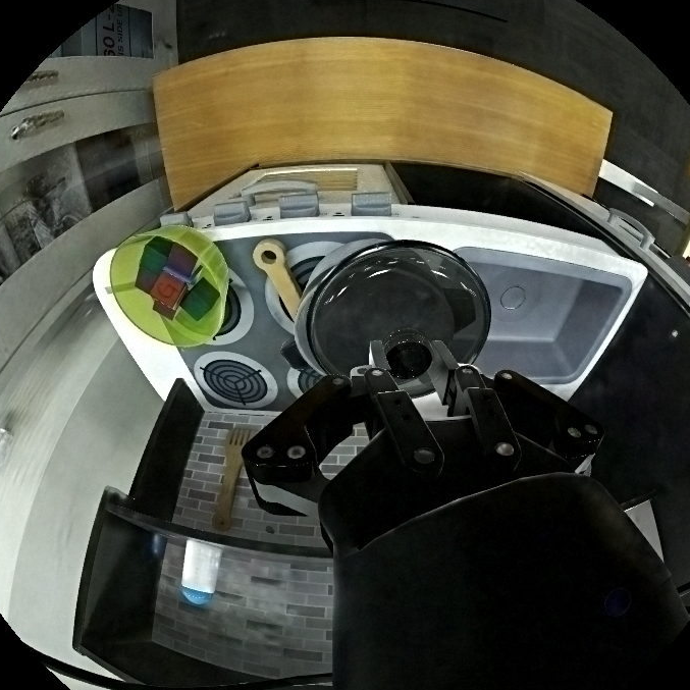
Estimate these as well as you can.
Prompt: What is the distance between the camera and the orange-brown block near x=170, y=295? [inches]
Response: around 8.6 inches

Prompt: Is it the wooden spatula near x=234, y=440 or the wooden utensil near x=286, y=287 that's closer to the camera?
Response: the wooden utensil

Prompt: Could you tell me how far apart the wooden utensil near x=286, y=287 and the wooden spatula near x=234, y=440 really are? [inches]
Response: around 9.7 inches

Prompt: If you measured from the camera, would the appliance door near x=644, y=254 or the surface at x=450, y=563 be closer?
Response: the surface at x=450, y=563

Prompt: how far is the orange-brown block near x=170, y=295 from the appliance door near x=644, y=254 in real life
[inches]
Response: around 20.6 inches

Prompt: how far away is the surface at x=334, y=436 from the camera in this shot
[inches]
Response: around 4.8 inches

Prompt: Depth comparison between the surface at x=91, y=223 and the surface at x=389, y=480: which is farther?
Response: the surface at x=91, y=223

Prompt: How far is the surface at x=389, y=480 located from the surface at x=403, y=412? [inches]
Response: around 1.0 inches

